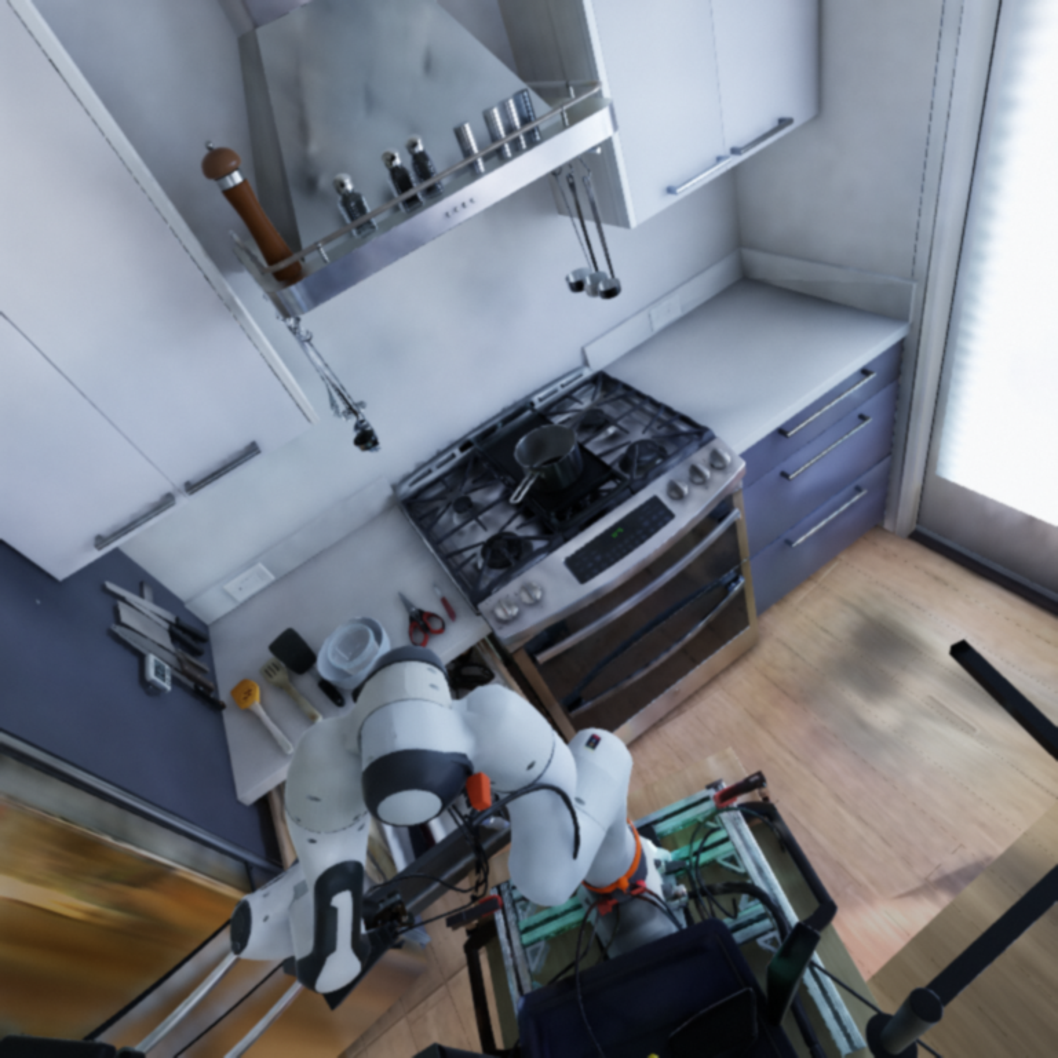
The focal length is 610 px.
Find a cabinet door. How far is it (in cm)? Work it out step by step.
Location: (95, 261)
Edge pixels: (9, 319), (158, 212)
Span in the image = √((158 - 9)² + (319 - 212)²) = 183 px
True span ≈ 30.0 cm
Distance = focal length · true span / span in the image = 610 · 30.0 / 183 = 100.0 cm
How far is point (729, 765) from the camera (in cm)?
124.2
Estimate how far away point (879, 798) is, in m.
1.750
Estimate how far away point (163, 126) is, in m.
1.225
